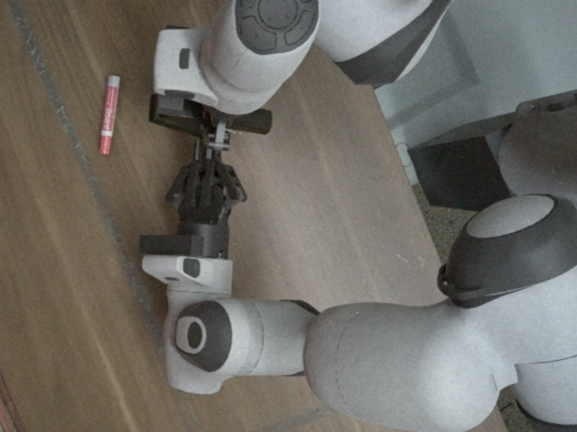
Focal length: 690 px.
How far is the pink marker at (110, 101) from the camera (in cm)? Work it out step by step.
Real span ≈ 9.4 cm
Edges: (106, 135), (114, 76)
Span in pixels = √((114 - 106)² + (135 - 76)²) = 60 px
Distance = focal length · real span / span in pixels = 690 · 9.4 / 60 = 108.1 cm
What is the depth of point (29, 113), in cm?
110.6
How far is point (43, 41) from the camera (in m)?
1.099
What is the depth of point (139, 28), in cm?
108.9
